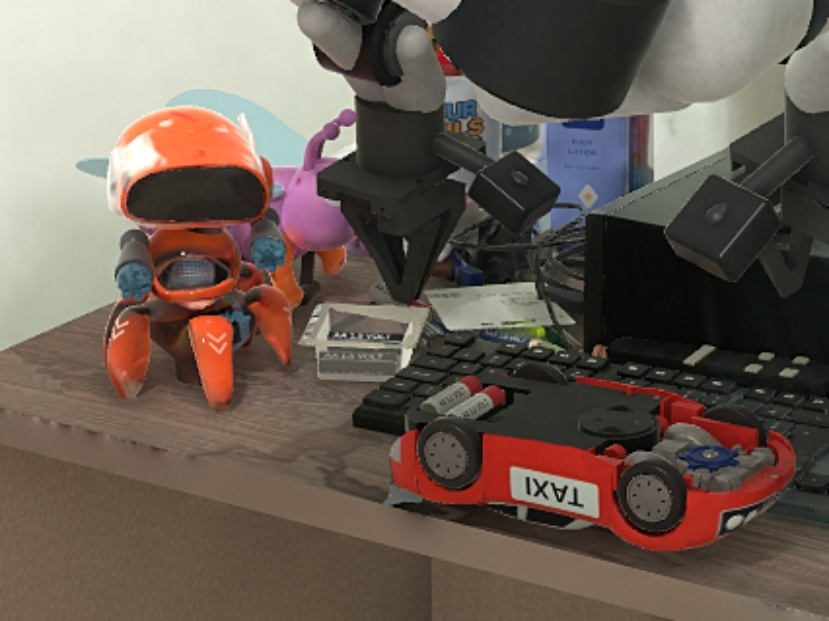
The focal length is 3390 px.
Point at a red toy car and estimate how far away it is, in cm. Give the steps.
Location: (567, 433)
Opposite edges: (407, 424), (788, 488)
Span in pixels = √((788 - 407)² + (488 - 424)²) = 386 px
Actual span ≈ 21.9 cm
Depth = focal length × actual span / span in pixels = 3390 × 21.9 / 386 = 192.3 cm
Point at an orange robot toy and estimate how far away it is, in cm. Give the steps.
Location: (187, 172)
Opposite edges: (197, 107), (197, 385)
Span in pixels = 385 - 107 = 278 px
Actual span ≈ 17.7 cm
Depth = focal length × actual span / span in pixels = 3390 × 17.7 / 278 = 215.8 cm
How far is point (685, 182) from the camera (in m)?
2.178
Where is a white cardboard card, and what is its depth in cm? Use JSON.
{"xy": [516, 304], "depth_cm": 223.2}
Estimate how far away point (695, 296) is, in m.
2.089
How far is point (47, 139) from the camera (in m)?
2.534
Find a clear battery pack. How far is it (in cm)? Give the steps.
Location: (337, 355)
Opposite edges: (299, 340), (415, 344)
Span in pixels = √((415 - 299)² + (344 - 340)²) = 116 px
Actual span ≈ 7.3 cm
Depth = focal length × actual span / span in pixels = 3390 × 7.3 / 116 = 213.3 cm
